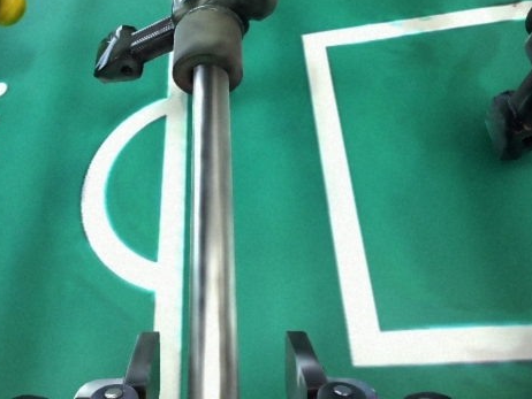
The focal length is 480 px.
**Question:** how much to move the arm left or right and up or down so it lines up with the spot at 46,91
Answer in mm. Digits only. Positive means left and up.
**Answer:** [+120, +107]

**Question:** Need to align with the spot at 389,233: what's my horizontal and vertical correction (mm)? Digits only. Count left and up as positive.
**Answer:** [-84, +27]

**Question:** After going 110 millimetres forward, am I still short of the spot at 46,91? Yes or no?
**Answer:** yes

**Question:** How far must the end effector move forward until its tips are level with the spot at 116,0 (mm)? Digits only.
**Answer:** 225

